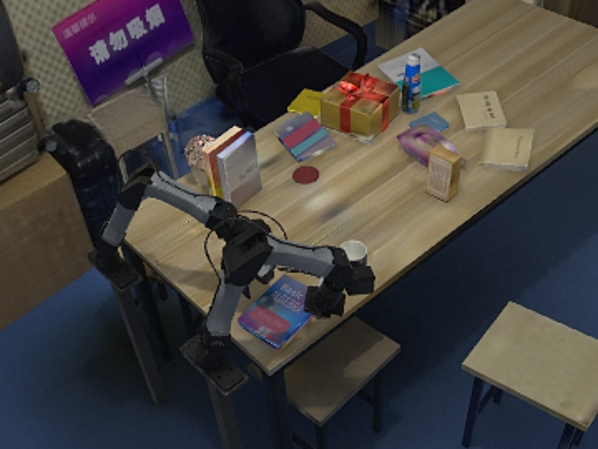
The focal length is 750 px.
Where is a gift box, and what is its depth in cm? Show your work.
Location: (354, 102)
Edges: (325, 93), (395, 119)
Apparent size = sqrt((395 - 325)^2 + (119 - 93)^2) = 75 px
Real size: about 26.3 cm
Depth = focal length * real size / apparent size = 750 * 26.3 / 75 = 263.0 cm
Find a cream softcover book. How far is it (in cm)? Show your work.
Location: (489, 115)
Edges: (460, 113), (501, 108)
Apparent size = sqrt((501 - 460)^2 + (113 - 108)^2) = 41 px
Real size: about 13.7 cm
Depth = focal length * real size / apparent size = 750 * 13.7 / 41 = 250.6 cm
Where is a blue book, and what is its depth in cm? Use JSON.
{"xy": [276, 310], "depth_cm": 208.6}
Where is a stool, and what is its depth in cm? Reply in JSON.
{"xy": [553, 355], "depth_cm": 223.0}
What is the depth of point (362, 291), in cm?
186.7
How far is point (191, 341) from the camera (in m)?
2.068
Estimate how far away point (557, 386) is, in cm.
215.5
